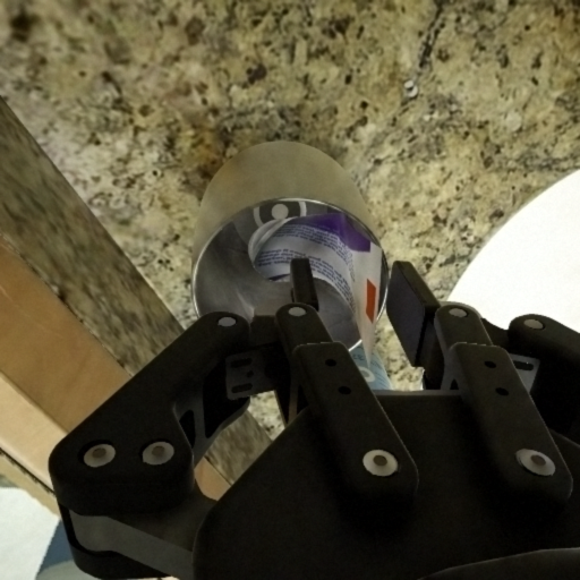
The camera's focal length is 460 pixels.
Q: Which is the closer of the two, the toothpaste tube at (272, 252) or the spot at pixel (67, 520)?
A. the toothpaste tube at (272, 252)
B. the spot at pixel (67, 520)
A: B. the spot at pixel (67, 520)
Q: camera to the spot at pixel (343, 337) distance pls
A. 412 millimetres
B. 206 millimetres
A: B. 206 millimetres
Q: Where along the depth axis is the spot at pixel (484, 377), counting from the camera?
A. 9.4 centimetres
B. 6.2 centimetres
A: A. 9.4 centimetres
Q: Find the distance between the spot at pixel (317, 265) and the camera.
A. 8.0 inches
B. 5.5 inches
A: A. 8.0 inches
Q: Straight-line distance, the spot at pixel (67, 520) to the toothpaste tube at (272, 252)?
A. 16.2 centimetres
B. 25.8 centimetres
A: A. 16.2 centimetres
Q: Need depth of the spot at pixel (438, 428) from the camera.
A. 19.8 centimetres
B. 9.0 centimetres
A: B. 9.0 centimetres
